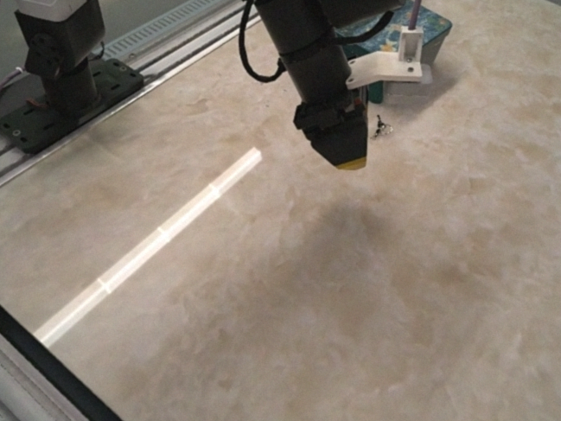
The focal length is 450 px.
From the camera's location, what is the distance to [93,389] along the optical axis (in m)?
0.400

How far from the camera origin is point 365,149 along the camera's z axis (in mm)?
457

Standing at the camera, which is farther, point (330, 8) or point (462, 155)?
point (462, 155)

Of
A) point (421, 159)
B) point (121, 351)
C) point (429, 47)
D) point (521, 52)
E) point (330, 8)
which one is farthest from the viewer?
point (521, 52)

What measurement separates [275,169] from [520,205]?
0.329 meters

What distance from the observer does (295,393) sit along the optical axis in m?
0.421

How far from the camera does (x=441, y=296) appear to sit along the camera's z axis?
50.4 cm

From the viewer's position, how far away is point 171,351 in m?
0.429

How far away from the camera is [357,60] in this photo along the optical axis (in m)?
0.459

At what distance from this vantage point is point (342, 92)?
1.437ft

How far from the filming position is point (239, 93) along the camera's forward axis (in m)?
0.669

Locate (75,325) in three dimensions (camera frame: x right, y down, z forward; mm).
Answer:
(-203, 114, 432)

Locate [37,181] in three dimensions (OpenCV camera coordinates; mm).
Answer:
(-294, -36, 530)

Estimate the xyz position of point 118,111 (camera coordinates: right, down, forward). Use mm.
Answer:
(-227, -138, 621)

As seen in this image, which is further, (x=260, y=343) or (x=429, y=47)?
(x=429, y=47)

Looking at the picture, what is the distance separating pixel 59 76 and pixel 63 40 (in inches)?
2.31

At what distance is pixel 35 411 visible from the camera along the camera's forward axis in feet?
1.393

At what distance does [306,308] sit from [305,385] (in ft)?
0.265

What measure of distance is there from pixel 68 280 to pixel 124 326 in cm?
8.1

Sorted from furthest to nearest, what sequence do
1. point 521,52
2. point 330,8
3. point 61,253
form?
point 521,52 > point 61,253 > point 330,8

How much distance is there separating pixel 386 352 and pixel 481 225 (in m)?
0.225

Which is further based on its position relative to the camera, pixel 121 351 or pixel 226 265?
pixel 226 265

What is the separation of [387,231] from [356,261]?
0.063 meters
